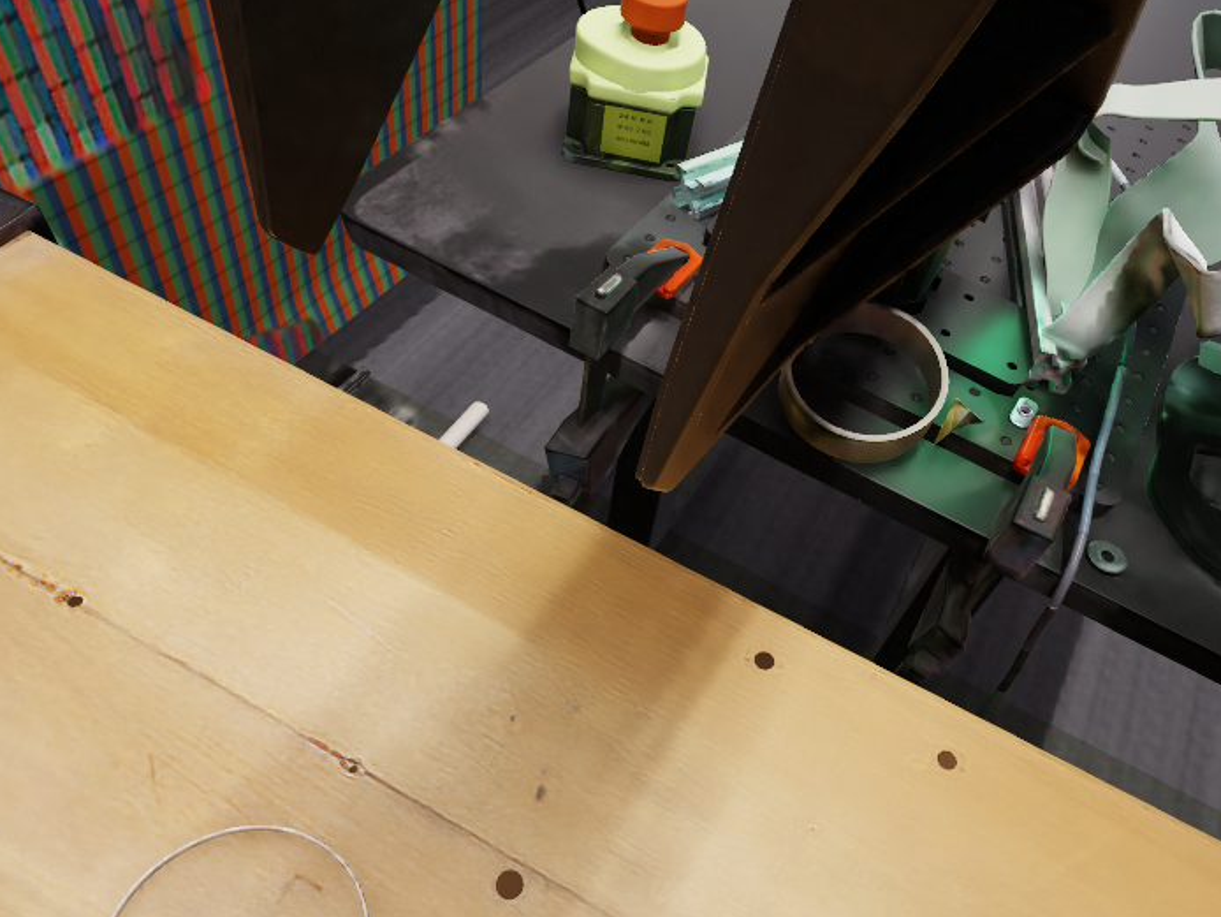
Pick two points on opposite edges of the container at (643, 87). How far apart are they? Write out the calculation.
Real size ≈ 8.3 cm
Edge pixels: (570, 63), (705, 85)
Size in pixels = √((705 - 570)² + (85 - 63)²) = 137 px
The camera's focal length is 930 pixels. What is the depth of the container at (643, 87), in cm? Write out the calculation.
Depth = focal length · real size / size in pixels = 930 · 8.3 / 137 = 56.3 cm
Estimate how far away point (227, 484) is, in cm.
38.9
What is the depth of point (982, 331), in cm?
51.7
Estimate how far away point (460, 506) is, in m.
0.400
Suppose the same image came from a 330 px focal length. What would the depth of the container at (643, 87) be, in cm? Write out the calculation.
Depth = focal length · real size / size in pixels = 330 · 8.3 / 137 = 20.0 cm
